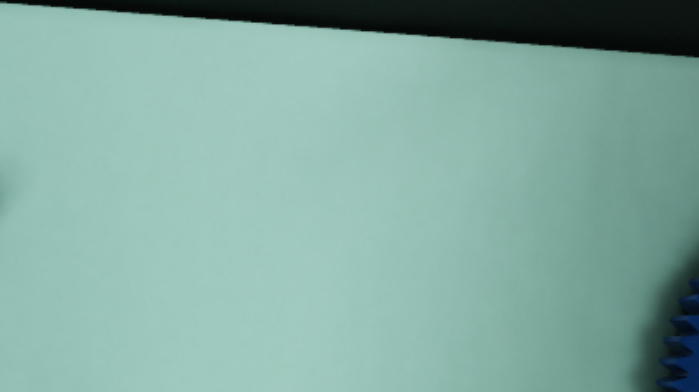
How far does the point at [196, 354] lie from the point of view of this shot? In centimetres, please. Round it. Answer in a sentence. The range from the camera to the point at [196, 354] is 20 centimetres.
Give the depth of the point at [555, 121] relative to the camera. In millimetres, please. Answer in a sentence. In this image, the depth of the point at [555, 121] is roughly 208 millimetres.
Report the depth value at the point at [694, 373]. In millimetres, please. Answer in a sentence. The camera is separated from the point at [694, 373] by 194 millimetres.
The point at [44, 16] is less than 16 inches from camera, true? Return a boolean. True
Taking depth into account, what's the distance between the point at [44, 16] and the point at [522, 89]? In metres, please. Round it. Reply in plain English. Straight-line distance, the point at [44, 16] to the point at [522, 89]: 0.07 metres.
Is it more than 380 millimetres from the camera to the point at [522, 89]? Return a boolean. False
